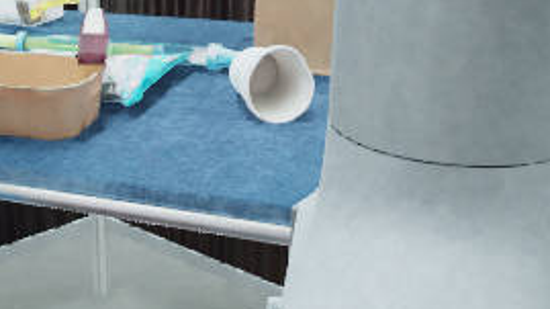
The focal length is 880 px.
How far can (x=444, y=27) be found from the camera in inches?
13.98

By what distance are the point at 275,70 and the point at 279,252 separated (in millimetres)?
703

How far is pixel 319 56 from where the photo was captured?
3.380ft

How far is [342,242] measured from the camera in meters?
0.391

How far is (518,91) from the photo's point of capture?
36.4 cm

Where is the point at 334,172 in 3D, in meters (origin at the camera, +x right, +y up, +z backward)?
(0.026, -0.008, -0.408)

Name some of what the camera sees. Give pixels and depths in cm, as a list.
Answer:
- long dark red bar (95, 43): 88.7 cm
- white paper cup (266, 86): 94.7 cm

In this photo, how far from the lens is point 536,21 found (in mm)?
353

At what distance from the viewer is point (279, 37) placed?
104.6 cm

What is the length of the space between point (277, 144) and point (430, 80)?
466 millimetres

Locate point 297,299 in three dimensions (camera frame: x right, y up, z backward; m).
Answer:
(0.009, -0.063, -0.388)

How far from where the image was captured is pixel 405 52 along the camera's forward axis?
365 mm

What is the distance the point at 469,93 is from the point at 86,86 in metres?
0.527

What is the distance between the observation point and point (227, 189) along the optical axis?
2.380 feet
